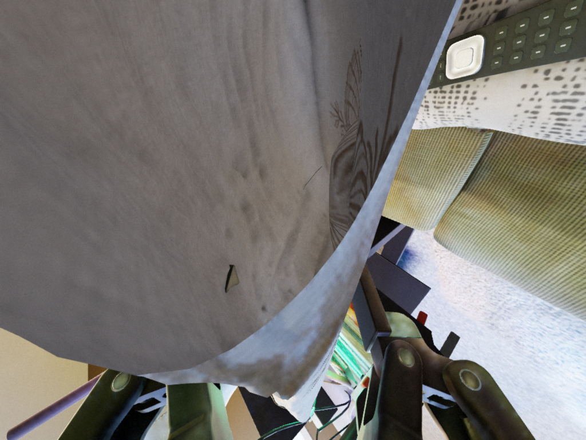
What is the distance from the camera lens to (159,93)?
79mm

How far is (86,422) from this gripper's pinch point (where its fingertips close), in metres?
0.09

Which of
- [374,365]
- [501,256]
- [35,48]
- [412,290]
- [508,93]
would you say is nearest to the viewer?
[35,48]

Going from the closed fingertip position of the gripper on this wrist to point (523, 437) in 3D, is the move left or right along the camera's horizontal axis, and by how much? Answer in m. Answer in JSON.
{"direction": "right", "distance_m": 0.063}

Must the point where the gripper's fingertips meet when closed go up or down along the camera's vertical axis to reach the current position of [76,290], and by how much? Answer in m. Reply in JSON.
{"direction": "up", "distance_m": 0.022}

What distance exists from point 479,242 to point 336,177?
0.46m

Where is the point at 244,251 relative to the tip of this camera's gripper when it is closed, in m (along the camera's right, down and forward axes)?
(-0.043, 0.000, 0.056)

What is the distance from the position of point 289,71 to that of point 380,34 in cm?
27.8

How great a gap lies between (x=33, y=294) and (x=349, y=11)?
11.68 inches

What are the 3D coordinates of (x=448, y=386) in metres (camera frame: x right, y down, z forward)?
(0.052, 0.055, 0.065)

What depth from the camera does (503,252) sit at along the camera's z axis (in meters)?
0.41

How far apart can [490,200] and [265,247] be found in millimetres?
474

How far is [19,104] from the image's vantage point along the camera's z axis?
0.081 feet

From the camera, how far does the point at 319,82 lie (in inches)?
13.29

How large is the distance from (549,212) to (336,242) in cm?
40.8

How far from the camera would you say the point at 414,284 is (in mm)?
956

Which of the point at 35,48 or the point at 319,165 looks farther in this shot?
the point at 319,165

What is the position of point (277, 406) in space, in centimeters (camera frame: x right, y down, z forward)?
(-7.1, 86.9, 91.4)

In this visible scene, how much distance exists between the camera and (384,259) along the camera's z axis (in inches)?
40.92

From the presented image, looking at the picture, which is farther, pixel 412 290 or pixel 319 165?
pixel 412 290

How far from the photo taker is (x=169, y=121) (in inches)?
3.36

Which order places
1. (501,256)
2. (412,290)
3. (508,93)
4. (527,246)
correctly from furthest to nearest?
(412,290)
(501,256)
(527,246)
(508,93)

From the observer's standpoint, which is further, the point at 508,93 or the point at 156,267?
the point at 508,93

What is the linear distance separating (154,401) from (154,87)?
0.12m

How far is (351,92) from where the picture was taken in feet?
0.86

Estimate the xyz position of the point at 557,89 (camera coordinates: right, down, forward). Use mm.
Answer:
(268, -132, 199)

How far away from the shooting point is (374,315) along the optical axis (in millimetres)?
84
